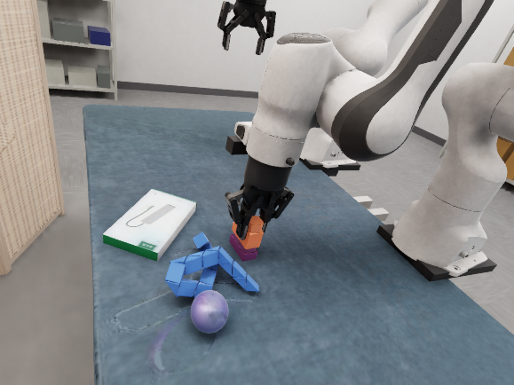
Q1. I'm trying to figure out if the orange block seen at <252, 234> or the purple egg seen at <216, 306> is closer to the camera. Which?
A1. the purple egg

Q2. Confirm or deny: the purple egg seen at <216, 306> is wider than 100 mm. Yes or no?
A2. no

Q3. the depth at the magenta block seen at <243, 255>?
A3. 624 mm

